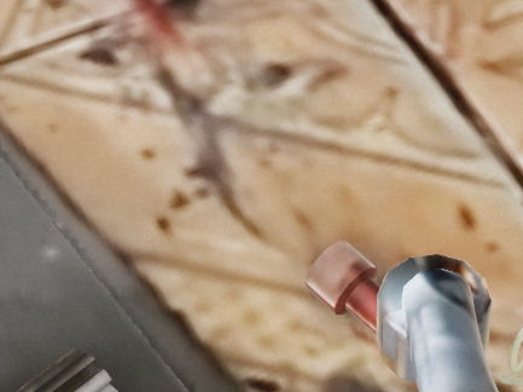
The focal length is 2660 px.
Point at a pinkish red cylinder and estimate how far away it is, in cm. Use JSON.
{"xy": [340, 276], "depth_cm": 59.6}
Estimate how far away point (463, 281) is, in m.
0.505
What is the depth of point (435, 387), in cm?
48.1
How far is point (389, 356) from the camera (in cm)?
51.5
